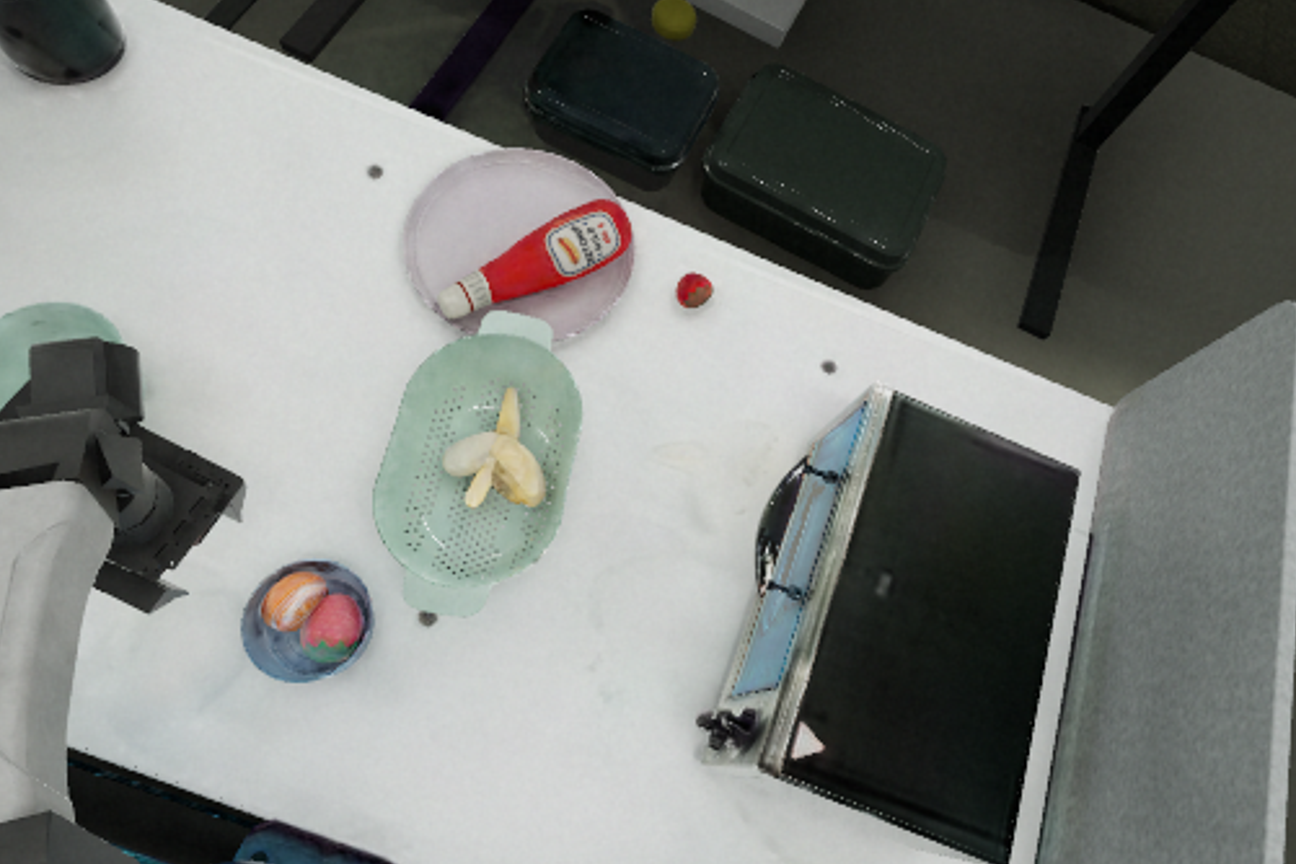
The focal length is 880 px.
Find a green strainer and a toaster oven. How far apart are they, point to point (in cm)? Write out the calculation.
Green strainer: at (516, 337), depth: about 91.4 cm
Toaster oven: at (860, 560), depth: about 79.0 cm
Difference in the image plane: about 39.9 cm
Depth difference = 91.4 - 79.0 = 12.4 cm
Distance = sqrt(difference in the image plane^2 + depth difference^2) = sqrt(39.9^2 + 12.4^2) = 41.8 cm
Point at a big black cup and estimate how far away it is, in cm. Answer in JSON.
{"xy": [27, 11], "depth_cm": 91.9}
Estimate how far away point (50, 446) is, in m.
0.493
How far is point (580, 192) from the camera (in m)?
1.108
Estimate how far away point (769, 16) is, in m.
1.999
